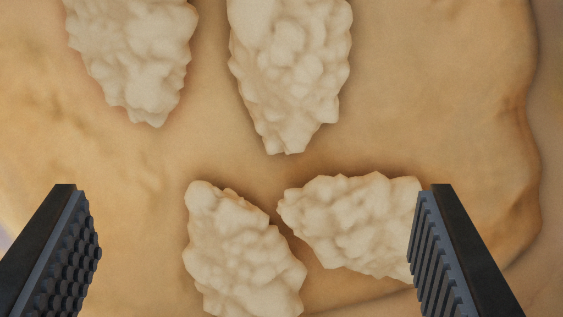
Operator: Looking at this photo, what's the depth of the surface at column 373, row 309?
Robot: 12.4 inches.
Operator: Should the TCP slide left or right to align with the surface at column 292, row 292?
Robot: Right.
Operator: Which way, and how far, should the hand shift sideways to be centered on the surface at column 206, row 141?
Robot: 1.3 inches to the left.
Operator: Operator check: the surface at column 373, row 309 left or right of TCP?
Robot: Right.
